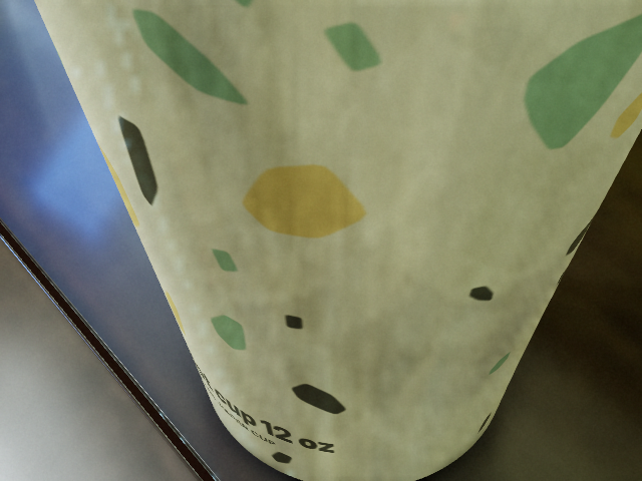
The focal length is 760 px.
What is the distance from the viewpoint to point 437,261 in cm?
8.1

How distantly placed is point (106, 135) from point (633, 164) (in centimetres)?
14.9

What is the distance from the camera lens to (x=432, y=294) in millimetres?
86

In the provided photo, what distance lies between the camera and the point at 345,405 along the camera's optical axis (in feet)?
0.35

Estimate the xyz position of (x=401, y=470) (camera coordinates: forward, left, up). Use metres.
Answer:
(0.126, -0.013, -0.038)

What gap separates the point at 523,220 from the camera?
3.14 inches

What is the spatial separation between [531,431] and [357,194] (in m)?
0.09

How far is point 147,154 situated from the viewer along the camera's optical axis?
0.08 m

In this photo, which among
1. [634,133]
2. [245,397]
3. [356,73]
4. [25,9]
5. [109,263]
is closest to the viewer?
[356,73]

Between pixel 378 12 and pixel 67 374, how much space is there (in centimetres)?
11.8

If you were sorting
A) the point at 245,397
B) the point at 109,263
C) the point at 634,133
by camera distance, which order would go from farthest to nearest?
the point at 109,263, the point at 245,397, the point at 634,133

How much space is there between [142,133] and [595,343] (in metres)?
0.11

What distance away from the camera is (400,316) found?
0.09m

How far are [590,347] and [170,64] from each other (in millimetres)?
116

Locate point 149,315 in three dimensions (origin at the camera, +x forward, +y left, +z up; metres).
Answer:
(0.161, 0.036, -0.016)

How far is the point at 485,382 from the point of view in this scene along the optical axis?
113mm

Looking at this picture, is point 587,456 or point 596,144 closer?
point 596,144

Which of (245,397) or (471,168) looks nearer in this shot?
(471,168)

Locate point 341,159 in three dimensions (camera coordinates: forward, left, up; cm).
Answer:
(6.8, -0.2, 0.7)

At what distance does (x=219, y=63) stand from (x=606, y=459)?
0.11 meters

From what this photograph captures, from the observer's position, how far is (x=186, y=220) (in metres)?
0.09

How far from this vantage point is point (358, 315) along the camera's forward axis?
0.290 feet

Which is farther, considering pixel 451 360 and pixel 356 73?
pixel 451 360
